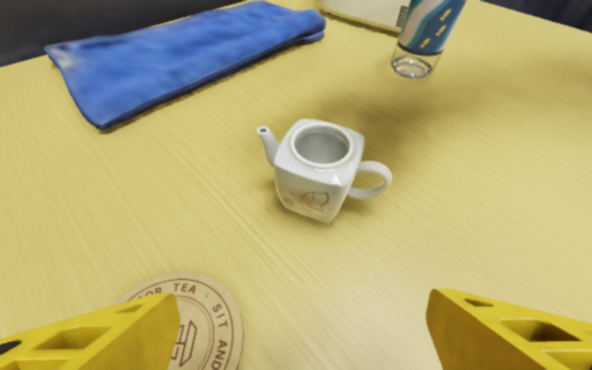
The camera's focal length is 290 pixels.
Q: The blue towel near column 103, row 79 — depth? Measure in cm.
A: 35.4
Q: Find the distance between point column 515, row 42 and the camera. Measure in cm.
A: 50.3
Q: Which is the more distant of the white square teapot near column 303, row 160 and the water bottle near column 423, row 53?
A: water bottle
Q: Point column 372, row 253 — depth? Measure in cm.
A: 23.3
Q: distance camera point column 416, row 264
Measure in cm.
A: 22.9
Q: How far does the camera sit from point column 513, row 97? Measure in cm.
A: 38.8
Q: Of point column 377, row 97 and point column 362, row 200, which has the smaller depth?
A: point column 362, row 200
